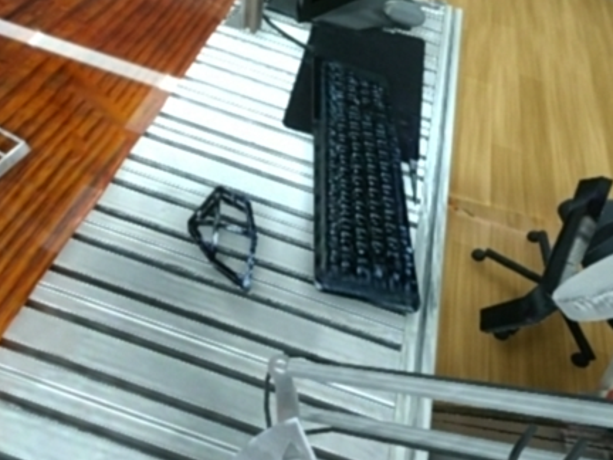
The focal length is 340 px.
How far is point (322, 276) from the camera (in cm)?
38.3
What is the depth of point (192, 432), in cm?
31.8
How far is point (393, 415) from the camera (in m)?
0.350
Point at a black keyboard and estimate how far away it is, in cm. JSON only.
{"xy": [358, 155], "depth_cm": 46.8}
